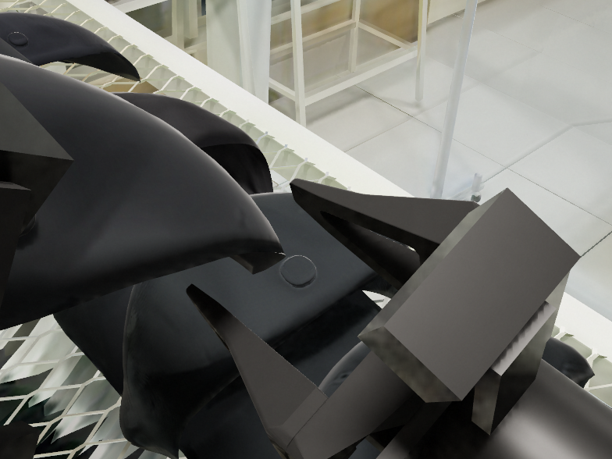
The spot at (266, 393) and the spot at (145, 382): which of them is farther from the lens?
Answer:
the spot at (145, 382)
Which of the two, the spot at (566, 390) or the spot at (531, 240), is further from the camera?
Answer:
the spot at (566, 390)
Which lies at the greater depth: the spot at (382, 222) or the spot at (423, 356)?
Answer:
the spot at (382, 222)
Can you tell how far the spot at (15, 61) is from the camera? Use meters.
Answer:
0.227 meters
